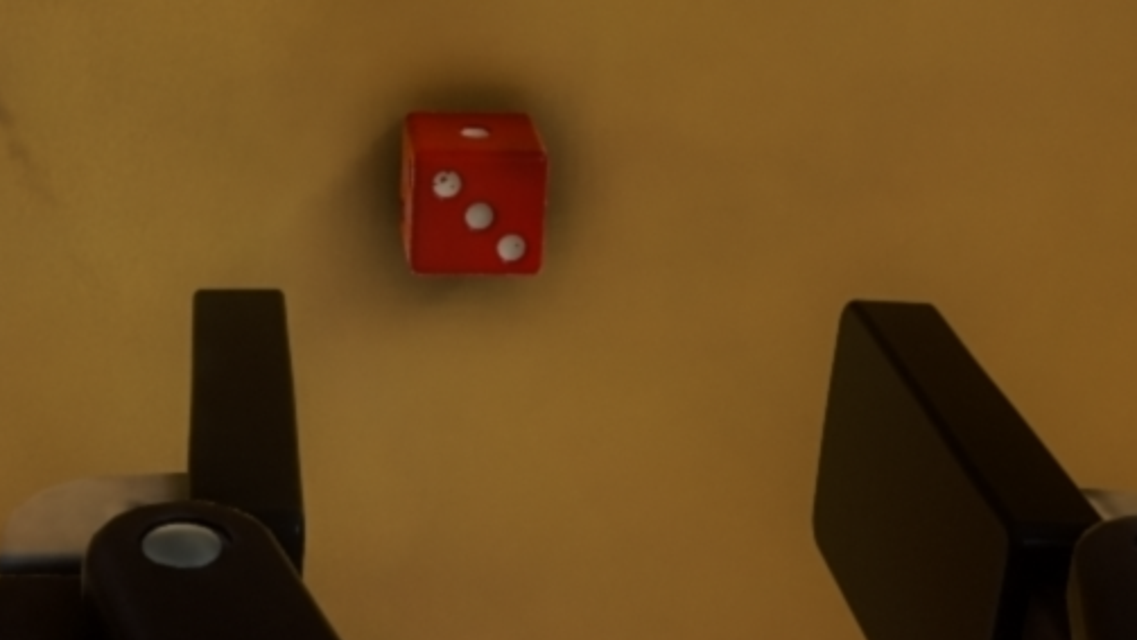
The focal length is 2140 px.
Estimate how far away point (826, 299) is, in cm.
25.0
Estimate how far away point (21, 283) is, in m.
0.25
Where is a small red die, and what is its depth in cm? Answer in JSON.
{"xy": [478, 170], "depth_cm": 22.7}
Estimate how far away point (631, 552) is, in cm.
26.1
